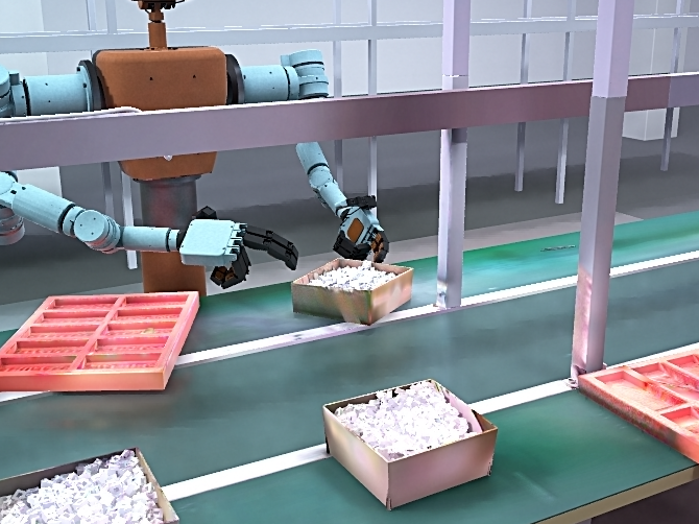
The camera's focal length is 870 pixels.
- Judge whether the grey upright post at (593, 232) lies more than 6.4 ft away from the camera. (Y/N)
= N
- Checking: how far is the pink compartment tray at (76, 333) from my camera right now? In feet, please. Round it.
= 6
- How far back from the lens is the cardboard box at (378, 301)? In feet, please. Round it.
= 6
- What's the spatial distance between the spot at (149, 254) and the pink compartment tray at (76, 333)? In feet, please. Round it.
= 1
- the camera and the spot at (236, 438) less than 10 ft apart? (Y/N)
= Y
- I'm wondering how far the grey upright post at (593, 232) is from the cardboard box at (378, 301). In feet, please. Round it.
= 2
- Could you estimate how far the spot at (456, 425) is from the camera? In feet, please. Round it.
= 4
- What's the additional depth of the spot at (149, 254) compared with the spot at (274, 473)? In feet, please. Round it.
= 3
